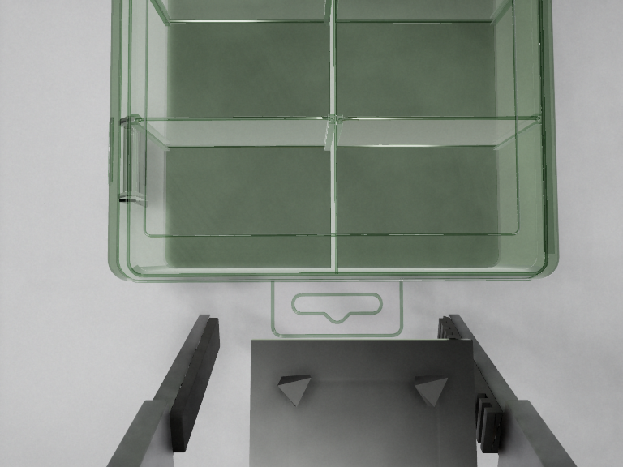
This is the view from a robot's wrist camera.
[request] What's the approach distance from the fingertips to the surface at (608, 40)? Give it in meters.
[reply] About 0.053 meters.
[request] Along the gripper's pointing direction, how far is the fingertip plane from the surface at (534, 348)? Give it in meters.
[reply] About 0.014 meters.
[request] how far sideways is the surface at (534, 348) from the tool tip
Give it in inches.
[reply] Right 3.1 inches.
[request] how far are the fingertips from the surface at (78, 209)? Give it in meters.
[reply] About 0.105 meters.
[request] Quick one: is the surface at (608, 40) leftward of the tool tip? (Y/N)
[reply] N.
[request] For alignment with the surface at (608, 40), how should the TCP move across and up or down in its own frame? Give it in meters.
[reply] Right 0.109 meters / up 0.097 meters.
